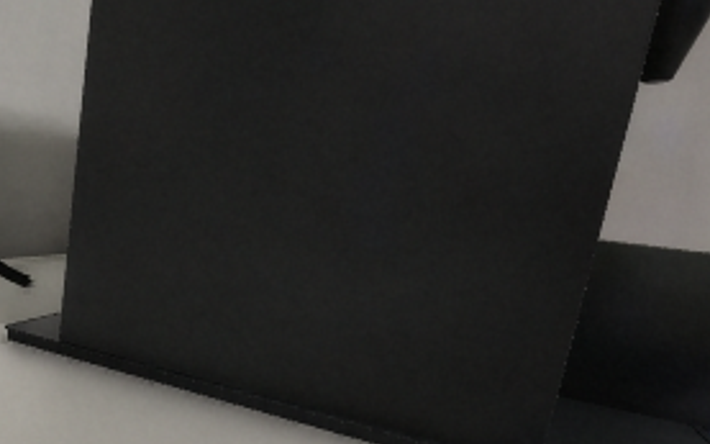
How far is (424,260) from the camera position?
222 millimetres

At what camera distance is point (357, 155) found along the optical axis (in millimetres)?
225

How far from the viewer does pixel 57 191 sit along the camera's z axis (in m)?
0.49

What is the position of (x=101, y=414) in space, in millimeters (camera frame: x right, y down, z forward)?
(-90, 68, 195)

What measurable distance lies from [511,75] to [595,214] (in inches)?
1.97

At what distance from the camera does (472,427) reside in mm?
219

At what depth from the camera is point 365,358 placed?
0.738ft

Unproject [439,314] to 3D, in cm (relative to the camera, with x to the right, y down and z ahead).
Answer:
(2.5, 3.3, 22.1)

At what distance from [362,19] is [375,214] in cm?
6.7

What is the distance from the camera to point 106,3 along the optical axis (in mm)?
240

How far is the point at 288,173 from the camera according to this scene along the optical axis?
0.23m

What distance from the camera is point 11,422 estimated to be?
0.564ft

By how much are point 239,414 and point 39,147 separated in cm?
35.4
